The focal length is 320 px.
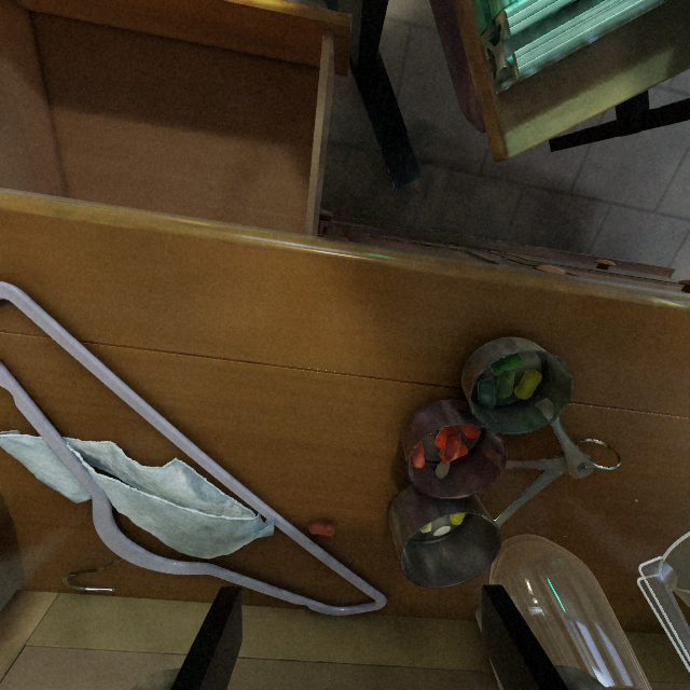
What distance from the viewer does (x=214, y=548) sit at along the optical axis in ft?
0.908

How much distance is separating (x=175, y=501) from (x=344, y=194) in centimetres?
93.1

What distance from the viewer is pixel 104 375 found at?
221 mm

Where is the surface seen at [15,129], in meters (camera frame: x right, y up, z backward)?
(-0.513, 0.335, -0.497)

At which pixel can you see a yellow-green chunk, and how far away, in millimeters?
(525,391), 225 millimeters

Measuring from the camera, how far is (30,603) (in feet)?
1.064

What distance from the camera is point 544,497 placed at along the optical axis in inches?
11.33

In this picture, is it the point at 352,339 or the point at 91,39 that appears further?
the point at 91,39

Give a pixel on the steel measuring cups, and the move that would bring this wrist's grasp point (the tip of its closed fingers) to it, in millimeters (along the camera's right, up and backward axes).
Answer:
[520, 415], offset (121, 44, -103)

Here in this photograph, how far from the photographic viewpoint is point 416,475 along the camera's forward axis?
0.246 meters

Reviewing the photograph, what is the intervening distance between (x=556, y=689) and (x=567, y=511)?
10.81 inches

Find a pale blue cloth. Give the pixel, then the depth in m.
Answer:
(182, 525), 0.258 m

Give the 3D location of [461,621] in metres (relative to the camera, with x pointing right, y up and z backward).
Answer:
(0.134, -0.317, -0.366)

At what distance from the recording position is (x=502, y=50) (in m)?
0.214

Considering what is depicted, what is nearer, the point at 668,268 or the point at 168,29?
the point at 168,29

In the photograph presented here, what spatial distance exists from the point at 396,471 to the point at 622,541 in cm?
25.0

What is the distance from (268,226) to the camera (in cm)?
63.4

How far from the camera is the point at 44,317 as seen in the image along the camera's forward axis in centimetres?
20.5

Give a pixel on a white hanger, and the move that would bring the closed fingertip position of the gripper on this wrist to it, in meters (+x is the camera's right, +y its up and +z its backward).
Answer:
(157,562), offset (-0.183, -0.112, -0.175)

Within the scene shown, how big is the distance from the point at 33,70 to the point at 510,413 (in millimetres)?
840

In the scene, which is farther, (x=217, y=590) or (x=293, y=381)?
(x=217, y=590)
